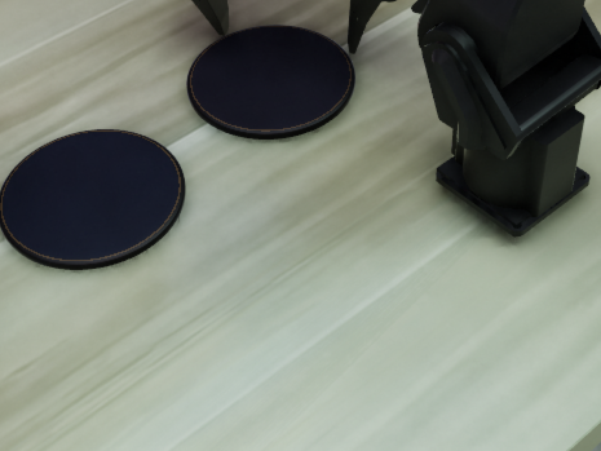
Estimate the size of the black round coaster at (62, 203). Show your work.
Physical size: about 11.2 cm
Edges: (1, 229), (182, 169)
Apparent size = sqrt((182 - 1)^2 + (229 - 169)^2) = 191 px
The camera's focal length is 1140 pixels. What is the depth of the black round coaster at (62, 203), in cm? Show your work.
Depth = focal length * physical size / apparent size = 1140 * 11.2 / 191 = 66.8 cm
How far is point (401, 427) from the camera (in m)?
0.556
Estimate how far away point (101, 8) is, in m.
0.818
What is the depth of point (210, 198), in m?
0.675
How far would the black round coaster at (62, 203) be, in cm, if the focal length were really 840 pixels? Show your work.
Depth = focal length * physical size / apparent size = 840 * 11.2 / 191 = 49.3 cm
